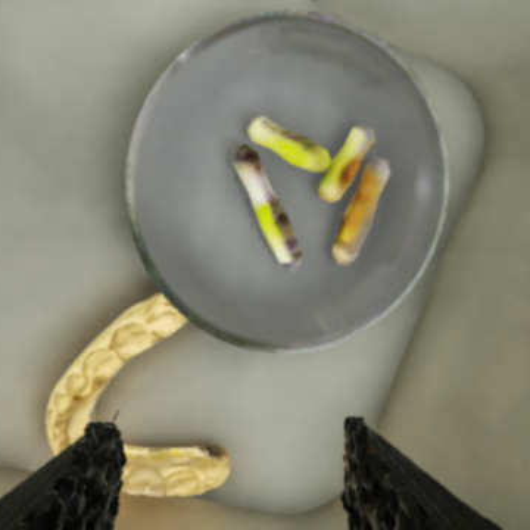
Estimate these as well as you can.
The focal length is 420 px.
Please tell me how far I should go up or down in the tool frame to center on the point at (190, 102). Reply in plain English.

From the hand camera's perspective, the point at (190, 102) is offset from the gripper centerline by 7.0 cm up.

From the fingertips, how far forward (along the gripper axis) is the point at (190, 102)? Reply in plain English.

Along the gripper's pointing direction, the point at (190, 102) lies ahead of the fingertips by 6.0 cm.

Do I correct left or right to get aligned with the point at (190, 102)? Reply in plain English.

For alignment with the point at (190, 102), the direction of travel is left.

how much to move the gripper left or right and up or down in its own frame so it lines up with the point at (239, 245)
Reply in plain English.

The alignment correction needed for the point at (239, 245) in gripper coordinates is 0.2 cm to the right and 2.6 cm up.

